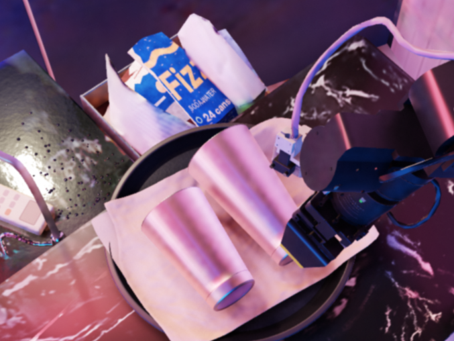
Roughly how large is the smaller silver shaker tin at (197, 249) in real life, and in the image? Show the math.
Physical span ≈ 15.0 cm
Opposite edges: (164, 199), (233, 304)
Span in the image = √((233 − 164)² + (304 − 199)²) = 126 px
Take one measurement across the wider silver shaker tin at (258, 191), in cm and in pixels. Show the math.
Physical span ≈ 7.6 cm
Opposite edges: (232, 218), (276, 174)
Span in the image = √((276 − 232)² + (218 − 174)²) = 62 px
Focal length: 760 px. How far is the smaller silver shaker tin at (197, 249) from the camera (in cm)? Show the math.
Distance from the camera = focal length × physical span / span in the image = 760 × 15.0 / 126 = 90.5 cm
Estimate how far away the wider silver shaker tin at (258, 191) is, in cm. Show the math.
Distance from the camera = focal length × physical span / span in the image = 760 × 7.6 / 62 = 93.2 cm
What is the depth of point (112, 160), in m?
1.120
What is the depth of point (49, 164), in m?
1.112
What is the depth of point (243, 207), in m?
0.918
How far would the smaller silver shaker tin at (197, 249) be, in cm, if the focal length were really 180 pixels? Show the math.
Distance from the camera = focal length × physical span / span in the image = 180 × 15.0 / 126 = 21.4 cm
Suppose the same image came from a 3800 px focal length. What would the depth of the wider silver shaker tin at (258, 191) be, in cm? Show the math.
Distance from the camera = focal length × physical span / span in the image = 3800 × 7.6 / 62 = 465.8 cm
